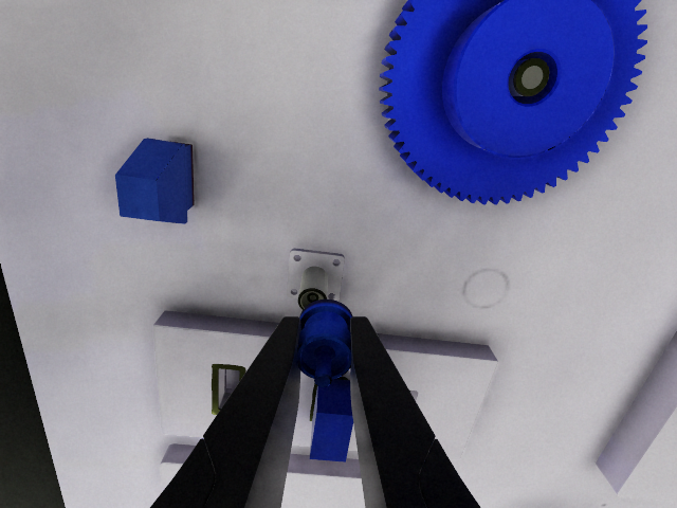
I'd like the distance from the camera to the surface at <256, 89>.
9.7 centimetres
distance camera the small blue stepped cylinder located at <318, 361>
8.1 centimetres
Determine the distance from the small blue stepped cylinder located at <318, 361> to the small blue block located at <152, 197>.
5.3 centimetres
